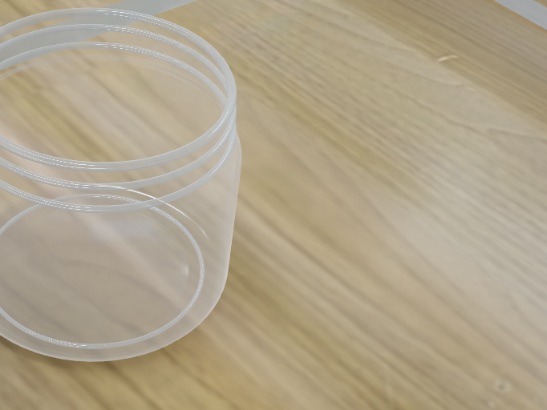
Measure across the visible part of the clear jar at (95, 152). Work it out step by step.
Real size ≈ 10.6 cm
Endpoints: (95, 8), (95, 361)
Apparent size = 361 - 8 = 353 px
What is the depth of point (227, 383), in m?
0.34
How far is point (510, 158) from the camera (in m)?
0.44
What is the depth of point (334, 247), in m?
0.39
